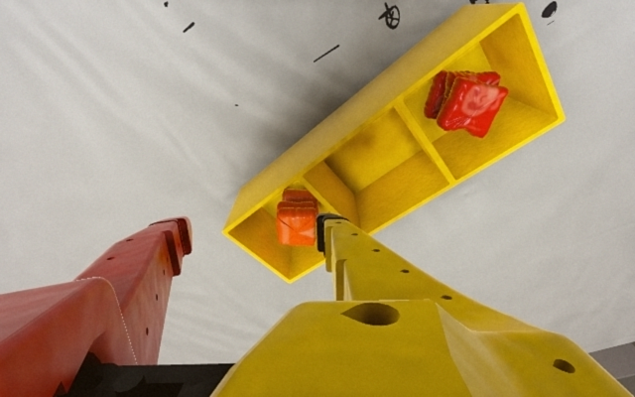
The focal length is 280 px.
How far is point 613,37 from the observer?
0.13 meters

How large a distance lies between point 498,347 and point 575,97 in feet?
0.57

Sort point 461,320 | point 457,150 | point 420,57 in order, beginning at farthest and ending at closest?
point 457,150, point 420,57, point 461,320

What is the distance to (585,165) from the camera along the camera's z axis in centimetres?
16.3

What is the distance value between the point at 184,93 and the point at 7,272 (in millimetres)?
206

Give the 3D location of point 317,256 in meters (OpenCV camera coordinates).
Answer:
(0.000, 0.031, 0.153)

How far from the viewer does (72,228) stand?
0.615 feet

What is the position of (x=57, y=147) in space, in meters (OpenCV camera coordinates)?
(-0.143, -0.028, 0.156)

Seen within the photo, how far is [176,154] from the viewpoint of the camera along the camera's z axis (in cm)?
15.9

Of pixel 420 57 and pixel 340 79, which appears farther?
pixel 340 79

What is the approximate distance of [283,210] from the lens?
147mm

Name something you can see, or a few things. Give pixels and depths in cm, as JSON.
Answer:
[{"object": "red candy", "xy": [474, 103], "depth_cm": 11.2}]

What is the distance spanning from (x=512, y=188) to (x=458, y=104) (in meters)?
0.09

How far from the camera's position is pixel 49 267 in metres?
0.21

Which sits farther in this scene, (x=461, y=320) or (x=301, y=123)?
(x=301, y=123)

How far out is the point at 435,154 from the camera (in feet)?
0.38

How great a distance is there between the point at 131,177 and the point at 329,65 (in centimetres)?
12.9

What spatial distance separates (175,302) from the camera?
0.23 m
